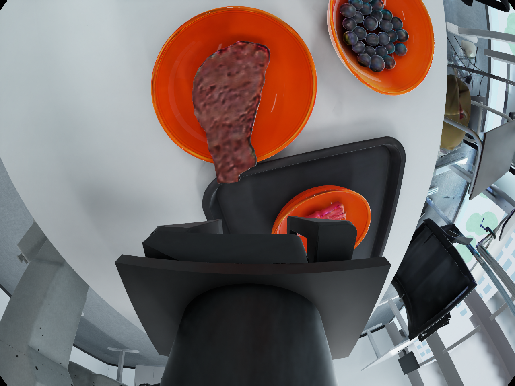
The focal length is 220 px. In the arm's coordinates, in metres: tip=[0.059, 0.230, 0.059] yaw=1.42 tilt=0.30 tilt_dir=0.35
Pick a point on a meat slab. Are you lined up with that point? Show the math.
Meat slab: pixel (234, 70)
Where the gripper would land: (243, 170)
Gap right in the picture ≈ -0.006 m
Gap up in the picture ≈ 0.114 m
Picture right, in the arm's axes = (cos(yaw), sin(yaw)) = (cos(1.42), sin(1.42)) = (0.150, 0.989)
Picture up, in the arm's axes = (-sin(yaw), cos(yaw)) = (-0.989, 0.150)
Move = gap right × picture right + gap up × picture up = -0.006 × (0.150, 0.989) + 0.114 × (-0.989, 0.150) = (-0.114, 0.011) m
New position = tip + move = (0.059, 0.230) + (-0.114, 0.011) = (-0.055, 0.241) m
Length of the move = √((-0.114)² + 0.011²) = 0.115 m
Lined up (within 0.02 m)? 0.115 ≥ 0.02, so no
